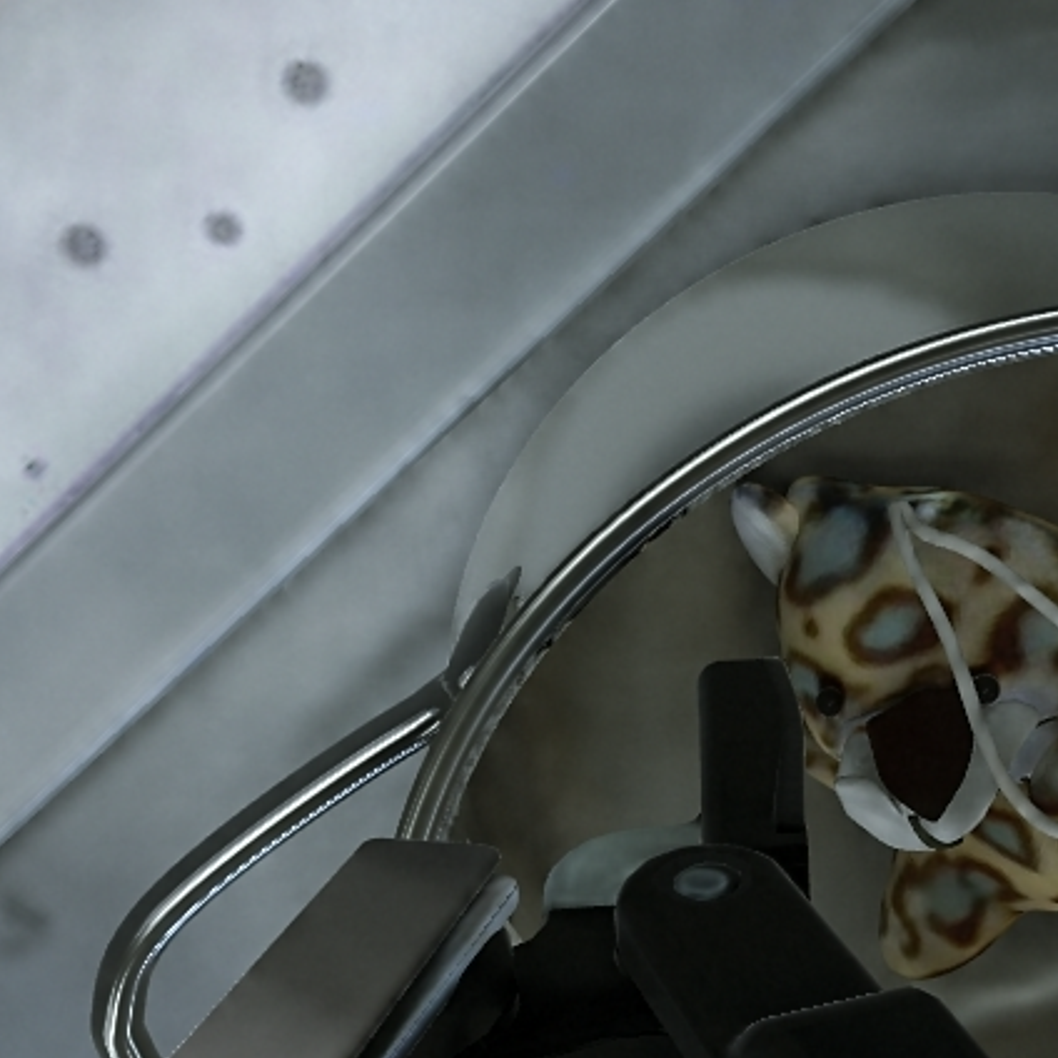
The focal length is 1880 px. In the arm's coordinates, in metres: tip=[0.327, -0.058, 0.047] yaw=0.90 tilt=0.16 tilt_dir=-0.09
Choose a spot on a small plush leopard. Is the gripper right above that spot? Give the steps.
Small plush leopard: at (926, 625)
Where the gripper would land: (994, 607)
Offset right in the image ≈ -0.007 m
Offset up in the image ≈ -0.001 m
Image right, in the arm's axes = (cos(yaw), sin(yaw)) = (cos(0.90), sin(0.90)) = (0.622, 0.783)
Image up, in the arm's axes = (-sin(yaw), cos(yaw)) = (-0.783, 0.622)
Move = offset right × image right + offset up × image up = -0.007 × (0.622, 0.783) + (-0.001) × (-0.783, 0.622) = (-0.004, -0.006) m
Target = tip + move = (0.327, -0.058) + (-0.004, -0.006) = (0.323, -0.064) m
Distance to move = √((-0.004)² + (-0.006)²) = 0.007 m
Lined up (within 0.02 m)? 0.007 < 0.02, so yes
